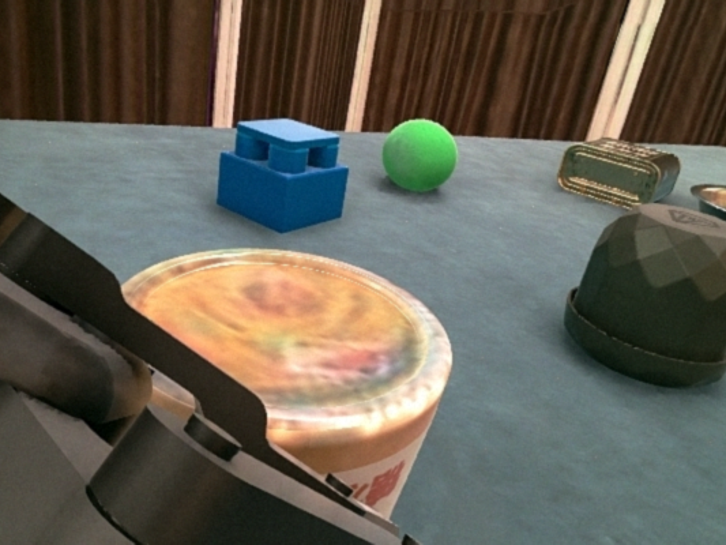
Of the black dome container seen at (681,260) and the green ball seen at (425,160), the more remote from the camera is the green ball.
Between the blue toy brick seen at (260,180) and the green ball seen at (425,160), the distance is one hundred sixty-eight millimetres.
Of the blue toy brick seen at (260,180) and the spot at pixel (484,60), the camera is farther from the spot at pixel (484,60).
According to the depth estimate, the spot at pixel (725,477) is two hundred thirty-nine millimetres from the camera.
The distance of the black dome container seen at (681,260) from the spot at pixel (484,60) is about one thousand fifty-six millimetres.
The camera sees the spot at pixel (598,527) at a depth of two hundred two millimetres.
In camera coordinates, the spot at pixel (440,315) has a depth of three hundred twenty-four millimetres.
